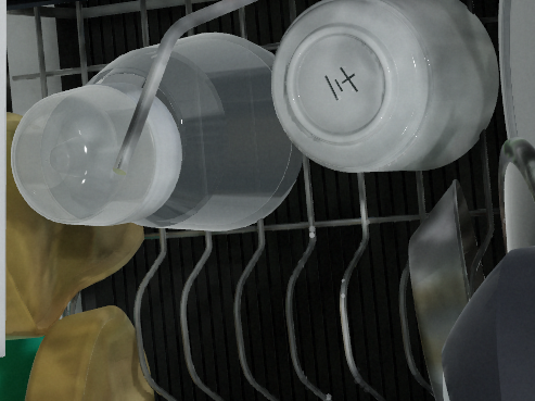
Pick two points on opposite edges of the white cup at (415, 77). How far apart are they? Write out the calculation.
Real span ≈ 10.7 cm
Edge pixels: (271, 82), (499, 75)
Span in pixels = √((499 − 271)² + (82 − 75)²) = 228 px
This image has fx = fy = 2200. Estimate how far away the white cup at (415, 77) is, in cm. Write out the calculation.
Depth = focal length × real span / span in pixels = 2200 × 10.7 / 228 = 103.2 cm
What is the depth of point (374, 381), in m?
1.110
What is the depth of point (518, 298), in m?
0.618
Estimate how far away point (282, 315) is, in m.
1.137
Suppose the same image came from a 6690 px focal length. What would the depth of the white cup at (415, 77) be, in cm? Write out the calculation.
Depth = focal length × real span / span in pixels = 6690 × 10.7 / 228 = 314.0 cm
